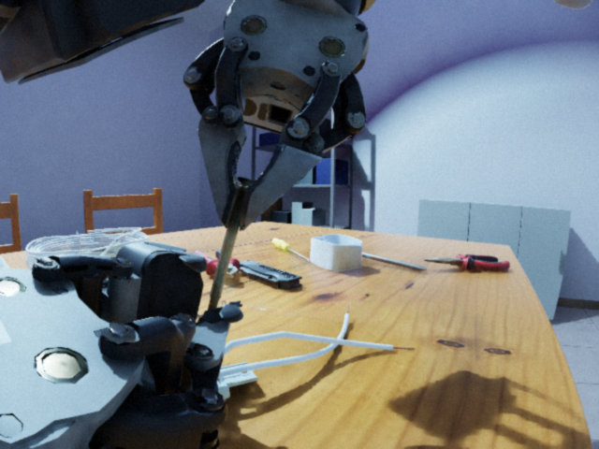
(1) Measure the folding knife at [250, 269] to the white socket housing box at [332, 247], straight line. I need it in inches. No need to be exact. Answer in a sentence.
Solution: The estimated distance from the white socket housing box at [332, 247] to the folding knife at [250, 269] is 5 inches.
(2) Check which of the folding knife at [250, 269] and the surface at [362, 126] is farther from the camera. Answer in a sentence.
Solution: Of the folding knife at [250, 269] and the surface at [362, 126], the more remote from the camera is the folding knife at [250, 269].
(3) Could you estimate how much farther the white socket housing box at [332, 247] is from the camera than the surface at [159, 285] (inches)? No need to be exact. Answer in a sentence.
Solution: Along the optical axis, the white socket housing box at [332, 247] is offset behind the surface at [159, 285] by 13 inches.
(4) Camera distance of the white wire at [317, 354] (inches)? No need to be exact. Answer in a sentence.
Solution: From the viewpoint of this photo, the white wire at [317, 354] is 7 inches away.
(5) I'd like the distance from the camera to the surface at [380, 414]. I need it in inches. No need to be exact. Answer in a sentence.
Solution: The camera's distance to the surface at [380, 414] comes out to 5 inches.
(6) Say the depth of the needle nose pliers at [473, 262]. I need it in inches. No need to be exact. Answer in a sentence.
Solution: The needle nose pliers at [473, 262] lie at roughly 16 inches from the camera.
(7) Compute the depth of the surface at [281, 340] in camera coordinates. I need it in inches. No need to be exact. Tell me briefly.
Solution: The surface at [281, 340] is at a depth of 9 inches.
